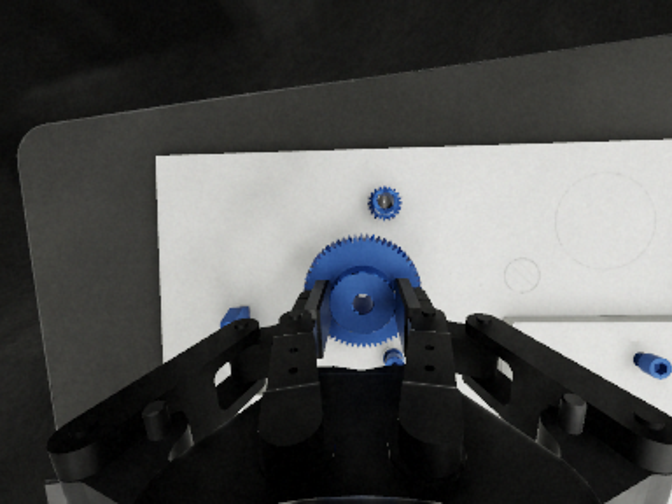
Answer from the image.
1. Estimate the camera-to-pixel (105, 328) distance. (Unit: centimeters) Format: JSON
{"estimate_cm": 23.8}
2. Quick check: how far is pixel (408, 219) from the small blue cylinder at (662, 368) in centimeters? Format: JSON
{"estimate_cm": 16.6}
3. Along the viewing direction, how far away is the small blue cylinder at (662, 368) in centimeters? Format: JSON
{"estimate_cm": 16.1}
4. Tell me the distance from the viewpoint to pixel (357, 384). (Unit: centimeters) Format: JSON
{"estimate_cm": 8.0}
